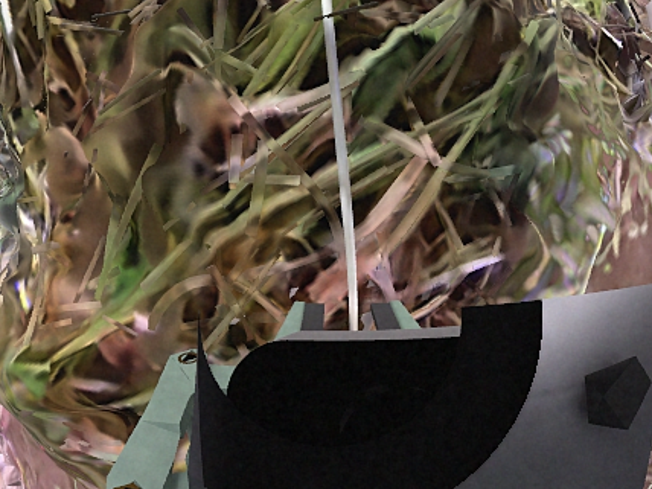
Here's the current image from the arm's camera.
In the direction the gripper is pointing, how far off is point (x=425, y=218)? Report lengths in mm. 51
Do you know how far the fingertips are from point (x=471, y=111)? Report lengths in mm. 126
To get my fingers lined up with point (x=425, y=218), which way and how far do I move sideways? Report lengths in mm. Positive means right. 44
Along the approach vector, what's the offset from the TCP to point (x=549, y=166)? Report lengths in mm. 82
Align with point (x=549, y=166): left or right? right
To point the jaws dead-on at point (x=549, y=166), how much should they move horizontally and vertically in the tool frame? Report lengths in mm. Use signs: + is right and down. 146, -71
